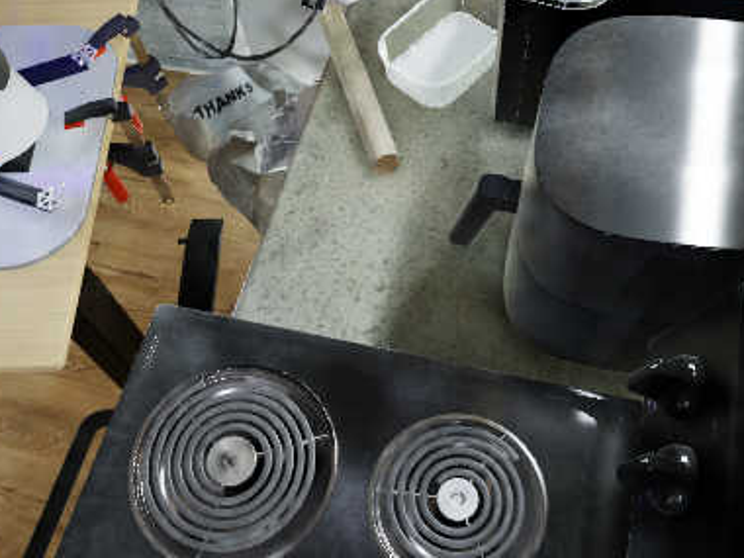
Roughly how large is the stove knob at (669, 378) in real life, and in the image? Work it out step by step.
True size ≈ 4.3 cm
Edges: (648, 364), (698, 398)
Apparent size = √((698 − 648)² + (398 − 364)²) = 60 px
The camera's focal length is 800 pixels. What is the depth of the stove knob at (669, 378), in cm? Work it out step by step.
Distance = focal length × true size / apparent size = 800 × 4.3 / 60 = 57.3 cm
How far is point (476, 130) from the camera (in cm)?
107.9
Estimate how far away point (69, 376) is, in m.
1.88
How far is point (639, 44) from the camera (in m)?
0.75
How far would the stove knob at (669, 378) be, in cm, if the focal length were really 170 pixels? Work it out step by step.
Distance = focal length × true size / apparent size = 170 × 4.3 / 60 = 12.2 cm
